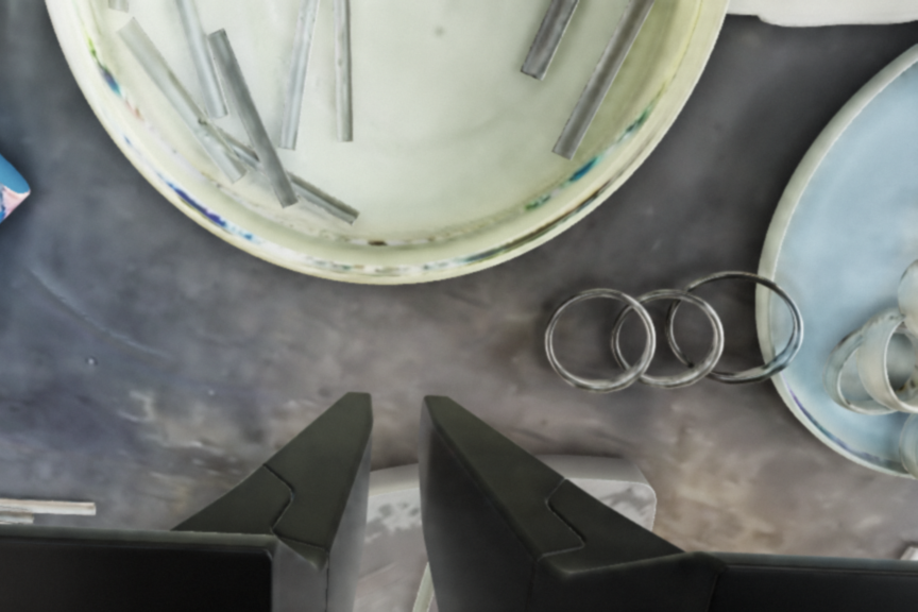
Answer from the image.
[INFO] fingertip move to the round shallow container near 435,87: 0.008m to the right / 0.053m up / 0.029m forward
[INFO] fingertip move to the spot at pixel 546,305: 0.033m to the right / 0.010m up / 0.032m forward
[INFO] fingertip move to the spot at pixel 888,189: 0.096m to the right / 0.034m up / 0.029m forward
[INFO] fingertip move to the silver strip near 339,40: 0.009m to the left / 0.061m up / 0.028m forward
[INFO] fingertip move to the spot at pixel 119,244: 0.054m to the left / 0.023m up / 0.032m forward
